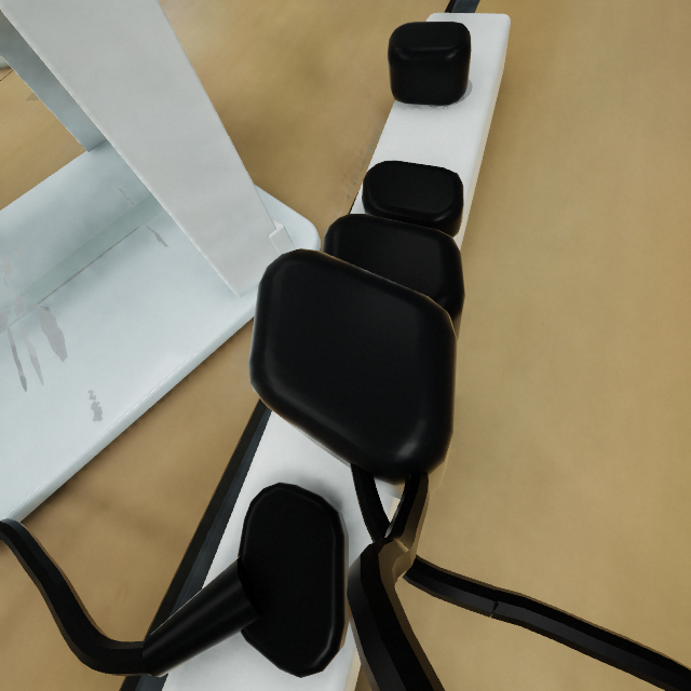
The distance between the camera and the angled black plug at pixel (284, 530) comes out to 4.0 in.
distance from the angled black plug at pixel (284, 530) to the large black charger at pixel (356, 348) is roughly 2.4 in
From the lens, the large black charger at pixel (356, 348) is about 3.0 in away.
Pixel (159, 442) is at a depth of 6.9 in.
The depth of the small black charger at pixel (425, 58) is 6.8 in.
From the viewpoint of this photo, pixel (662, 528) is 4.7 in away.
